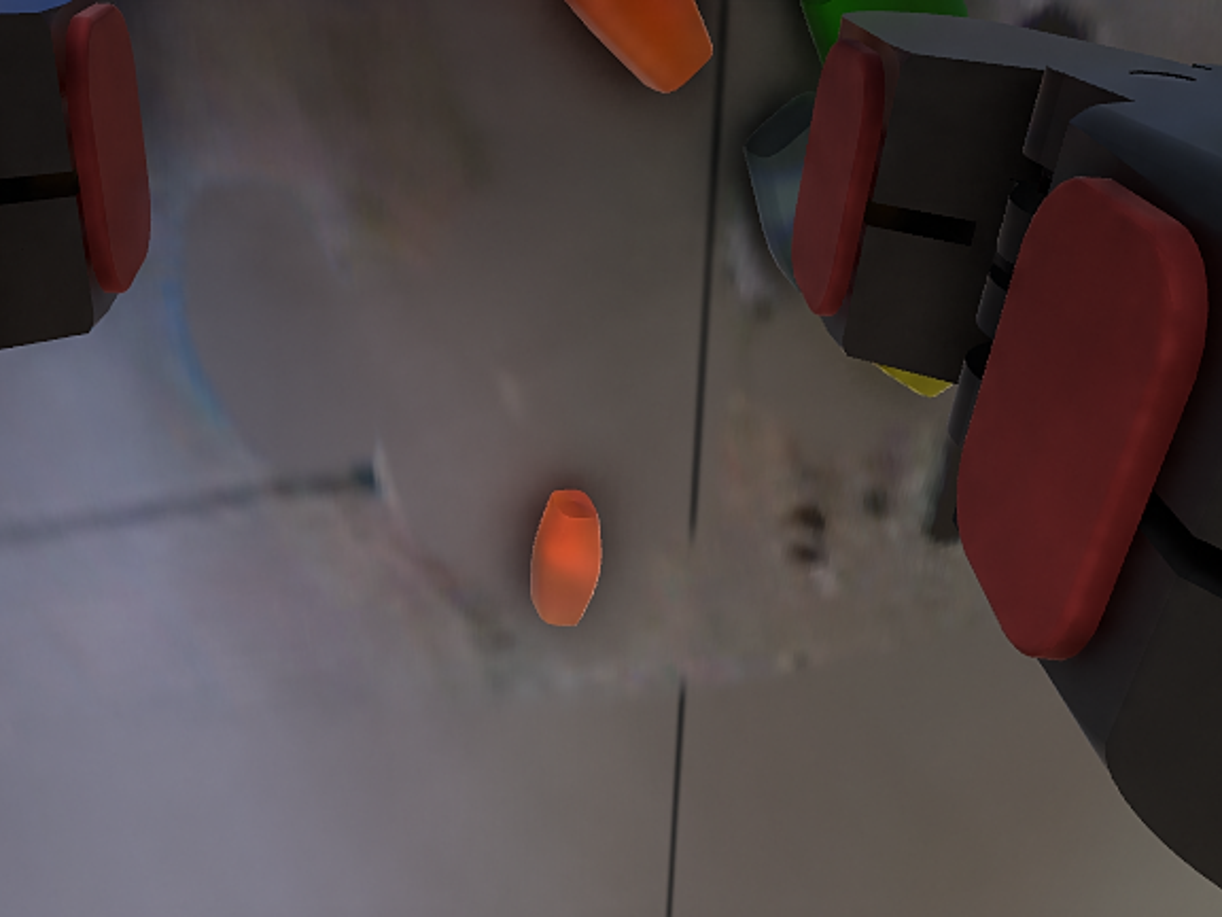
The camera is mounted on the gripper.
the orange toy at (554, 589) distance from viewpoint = 9in
